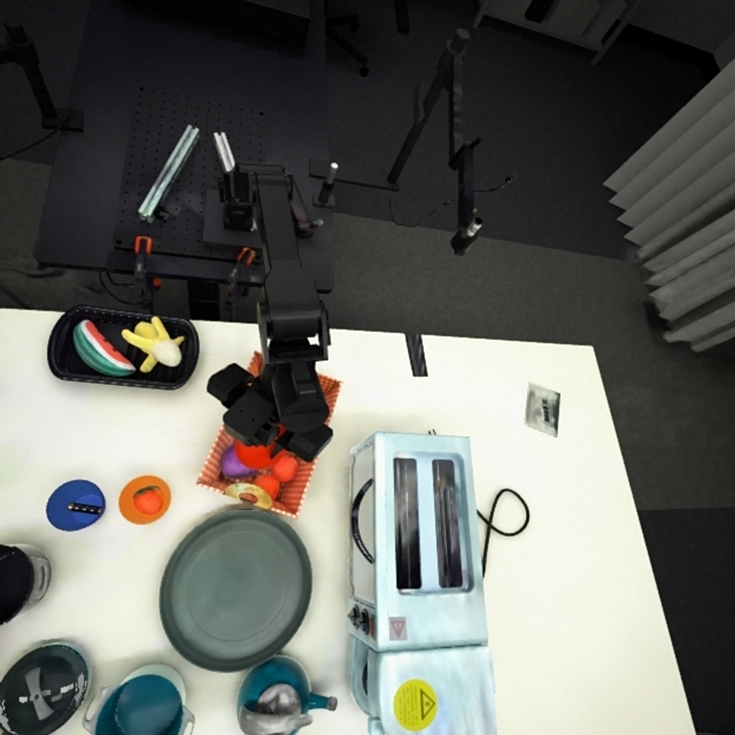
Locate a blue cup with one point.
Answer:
(94,495)

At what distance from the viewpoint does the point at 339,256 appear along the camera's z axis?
205.0cm

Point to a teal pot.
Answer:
(128, 709)

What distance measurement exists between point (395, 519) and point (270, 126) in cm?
101.2

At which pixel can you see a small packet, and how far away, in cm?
(540, 418), 109.5 cm

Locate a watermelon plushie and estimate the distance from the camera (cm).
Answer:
(95, 351), 81.1 cm

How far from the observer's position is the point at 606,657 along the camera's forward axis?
936 mm

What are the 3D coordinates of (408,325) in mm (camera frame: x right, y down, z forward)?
(186, -191, 2025)

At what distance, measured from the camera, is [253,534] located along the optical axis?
2.685 ft

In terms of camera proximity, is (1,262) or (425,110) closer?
(425,110)

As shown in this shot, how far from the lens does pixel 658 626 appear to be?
0.99 meters

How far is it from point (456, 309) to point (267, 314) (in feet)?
5.69

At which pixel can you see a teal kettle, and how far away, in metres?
[252, 722], 0.632 metres

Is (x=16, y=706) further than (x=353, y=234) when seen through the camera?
No

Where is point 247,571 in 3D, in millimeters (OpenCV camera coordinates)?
(-214, 364, 795)

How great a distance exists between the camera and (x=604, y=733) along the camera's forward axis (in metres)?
0.88

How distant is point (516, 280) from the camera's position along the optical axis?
7.607ft

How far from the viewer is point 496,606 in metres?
0.91

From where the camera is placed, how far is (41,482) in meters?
0.76

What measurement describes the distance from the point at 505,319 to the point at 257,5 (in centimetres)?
159.2

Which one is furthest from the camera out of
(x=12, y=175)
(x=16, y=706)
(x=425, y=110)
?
(x=12, y=175)

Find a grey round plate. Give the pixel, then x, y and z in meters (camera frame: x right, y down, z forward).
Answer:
[214,579], at (-0.267, 0.370, 0.776)

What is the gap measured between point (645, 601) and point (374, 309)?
4.612 feet
